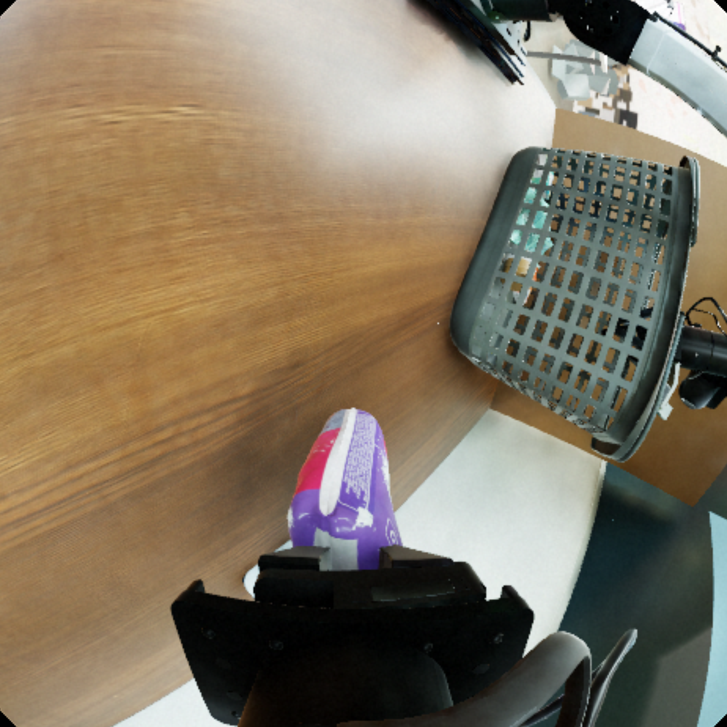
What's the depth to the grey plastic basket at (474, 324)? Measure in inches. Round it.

about 16 in

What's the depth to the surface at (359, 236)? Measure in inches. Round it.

about 10 in

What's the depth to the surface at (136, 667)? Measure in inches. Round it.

about 8 in

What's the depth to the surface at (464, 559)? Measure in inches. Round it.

about 21 in

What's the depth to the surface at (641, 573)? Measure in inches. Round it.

about 19 in

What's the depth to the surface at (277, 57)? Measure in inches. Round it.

about 5 in

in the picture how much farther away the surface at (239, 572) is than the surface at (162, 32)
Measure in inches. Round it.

about 8 in

